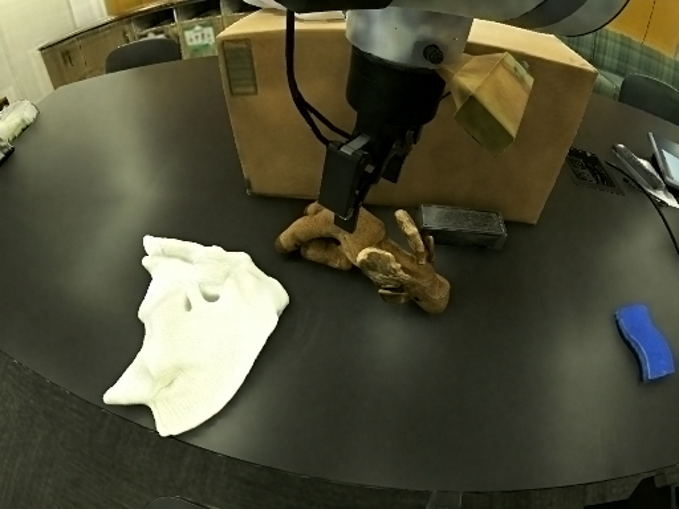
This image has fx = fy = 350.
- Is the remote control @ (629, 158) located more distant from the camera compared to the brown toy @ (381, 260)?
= yes
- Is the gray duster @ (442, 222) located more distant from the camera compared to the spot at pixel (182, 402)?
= yes
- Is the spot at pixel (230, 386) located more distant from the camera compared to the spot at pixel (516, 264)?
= no
